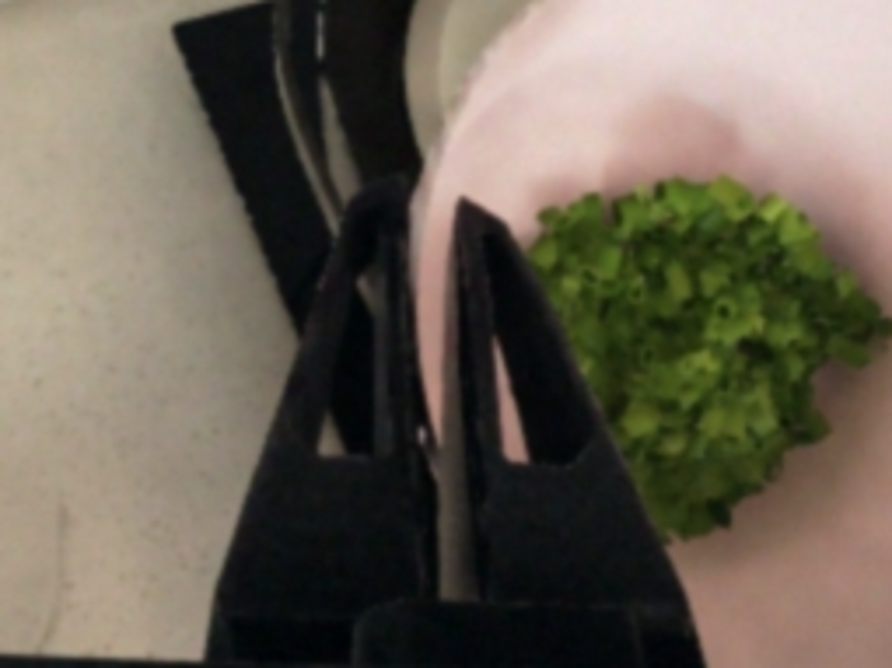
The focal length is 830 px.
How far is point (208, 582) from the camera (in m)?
0.35
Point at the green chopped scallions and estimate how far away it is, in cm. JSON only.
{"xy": [659, 375], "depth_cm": 15.3}
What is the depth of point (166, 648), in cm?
33.5
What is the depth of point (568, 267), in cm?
15.8
